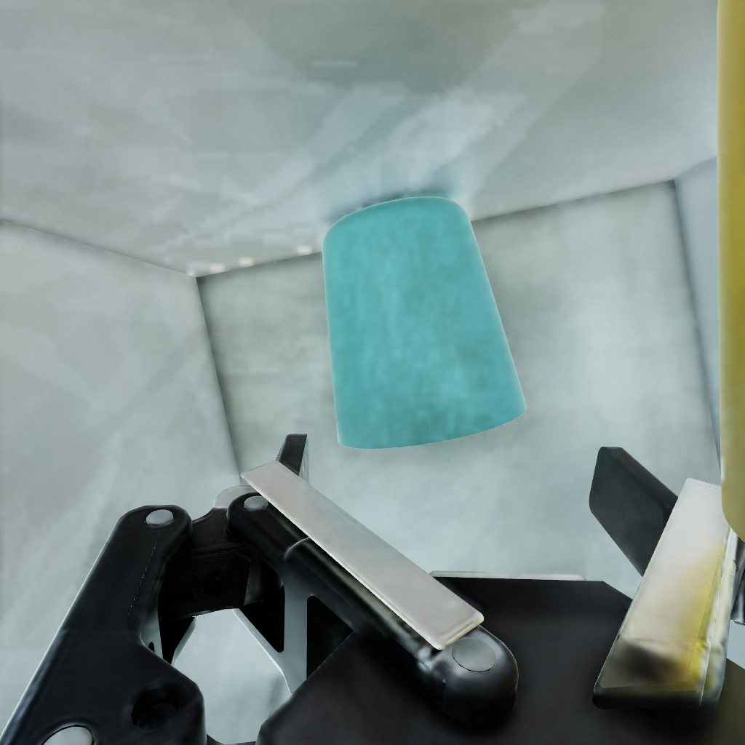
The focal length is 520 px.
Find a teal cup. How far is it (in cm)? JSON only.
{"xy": [420, 284], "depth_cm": 17.5}
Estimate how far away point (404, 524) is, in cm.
26.8
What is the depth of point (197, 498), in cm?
21.4
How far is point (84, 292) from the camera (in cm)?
16.1
